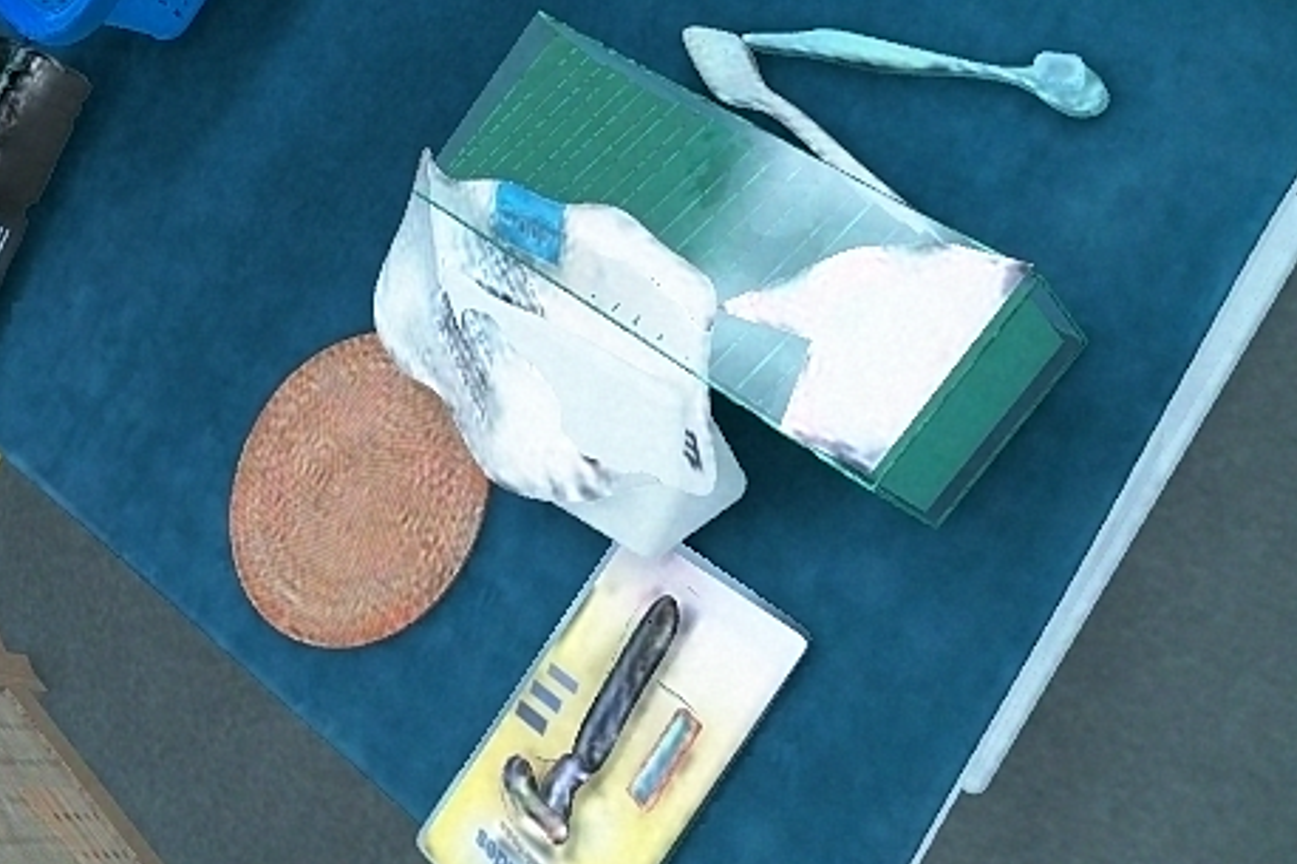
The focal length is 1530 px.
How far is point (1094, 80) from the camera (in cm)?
61.8
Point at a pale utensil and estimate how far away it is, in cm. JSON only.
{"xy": [1049, 77], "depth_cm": 61.9}
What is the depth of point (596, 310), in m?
0.618
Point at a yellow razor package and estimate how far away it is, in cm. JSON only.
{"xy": [618, 735], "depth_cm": 64.2}
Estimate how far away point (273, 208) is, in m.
0.838
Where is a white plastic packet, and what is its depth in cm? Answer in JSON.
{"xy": [647, 491], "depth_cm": 62.9}
